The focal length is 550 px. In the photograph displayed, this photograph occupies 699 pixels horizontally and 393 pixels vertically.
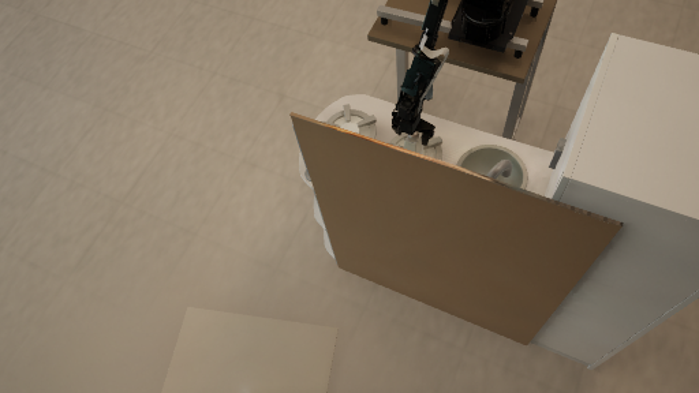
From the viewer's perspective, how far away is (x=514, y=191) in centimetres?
91.5

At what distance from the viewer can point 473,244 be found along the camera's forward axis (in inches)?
45.55

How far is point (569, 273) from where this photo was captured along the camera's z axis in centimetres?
107.3

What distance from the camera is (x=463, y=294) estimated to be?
143.2 centimetres

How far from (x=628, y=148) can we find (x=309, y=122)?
21.02 inches

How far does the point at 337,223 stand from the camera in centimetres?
139.9

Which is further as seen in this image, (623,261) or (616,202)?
(623,261)

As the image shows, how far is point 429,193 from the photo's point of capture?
1049 millimetres

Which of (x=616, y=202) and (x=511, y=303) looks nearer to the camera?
(x=616, y=202)

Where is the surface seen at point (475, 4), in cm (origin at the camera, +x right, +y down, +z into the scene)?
(27.6, -42.0, 120.9)

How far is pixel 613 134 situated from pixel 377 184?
0.444 m

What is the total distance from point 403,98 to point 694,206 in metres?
0.551

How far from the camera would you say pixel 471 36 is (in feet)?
4.100

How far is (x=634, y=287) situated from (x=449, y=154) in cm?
48.2

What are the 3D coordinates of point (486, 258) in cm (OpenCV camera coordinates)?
(29.4, 13.3, 118.4)

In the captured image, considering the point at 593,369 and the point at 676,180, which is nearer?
the point at 676,180

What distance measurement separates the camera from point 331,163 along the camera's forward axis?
1.126 meters
